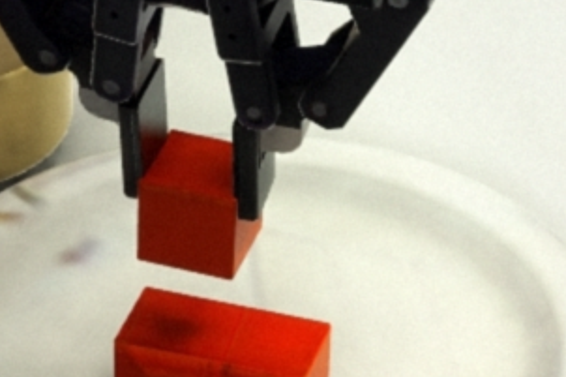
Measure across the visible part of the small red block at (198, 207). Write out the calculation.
Real size ≈ 3.8 cm
Endpoints: (185, 269), (214, 139)
Apparent size = √((214 - 185)² + (269 - 139)²) = 133 px
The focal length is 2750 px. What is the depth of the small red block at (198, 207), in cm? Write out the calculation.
Distance from the camera = focal length × real size / apparent size = 2750 × 3.8 / 133 = 78.6 cm
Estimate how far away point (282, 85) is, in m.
0.734
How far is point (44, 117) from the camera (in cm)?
91.8
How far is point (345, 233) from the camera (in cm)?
90.3
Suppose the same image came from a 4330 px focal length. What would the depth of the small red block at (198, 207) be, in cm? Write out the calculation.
Distance from the camera = focal length × real size / apparent size = 4330 × 3.8 / 133 = 123.7 cm
